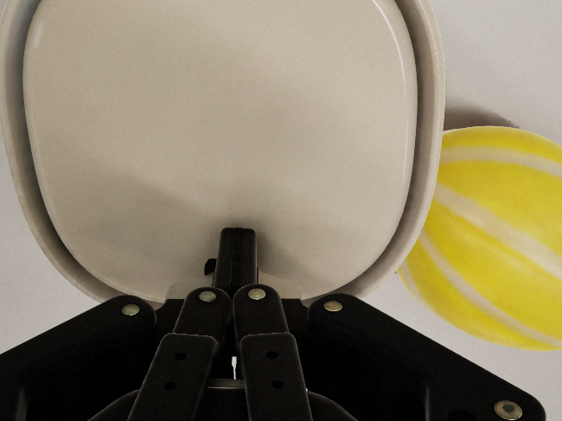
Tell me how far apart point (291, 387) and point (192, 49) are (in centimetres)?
9.9

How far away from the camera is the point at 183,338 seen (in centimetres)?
14.5

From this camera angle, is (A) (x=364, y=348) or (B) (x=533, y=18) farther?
(B) (x=533, y=18)

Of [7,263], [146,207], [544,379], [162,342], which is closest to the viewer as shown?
[162,342]

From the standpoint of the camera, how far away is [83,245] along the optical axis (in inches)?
8.33

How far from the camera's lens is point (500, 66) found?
1.090 ft

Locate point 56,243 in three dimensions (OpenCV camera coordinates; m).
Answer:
(-0.072, 0.011, 0.217)

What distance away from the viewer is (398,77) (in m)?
0.190

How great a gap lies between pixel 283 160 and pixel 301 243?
0.028 meters

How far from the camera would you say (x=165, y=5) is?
0.181m

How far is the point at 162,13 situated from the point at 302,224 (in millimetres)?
74

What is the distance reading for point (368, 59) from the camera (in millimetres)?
188

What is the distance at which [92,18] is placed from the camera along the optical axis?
7.15 inches

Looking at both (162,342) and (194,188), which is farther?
(194,188)

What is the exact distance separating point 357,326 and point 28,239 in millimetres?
265

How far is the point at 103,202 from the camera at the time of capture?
20.5 centimetres

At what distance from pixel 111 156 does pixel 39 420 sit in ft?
0.262

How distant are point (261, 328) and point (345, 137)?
6.9 cm

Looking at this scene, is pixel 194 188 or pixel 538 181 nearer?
pixel 194 188

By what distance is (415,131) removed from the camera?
0.201m

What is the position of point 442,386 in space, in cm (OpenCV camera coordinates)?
(3.2, 3.5, 13.7)

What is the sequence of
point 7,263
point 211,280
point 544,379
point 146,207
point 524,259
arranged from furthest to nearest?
1. point 544,379
2. point 7,263
3. point 524,259
4. point 146,207
5. point 211,280

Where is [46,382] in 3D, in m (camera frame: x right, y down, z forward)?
(-0.050, 0.037, 0.144)
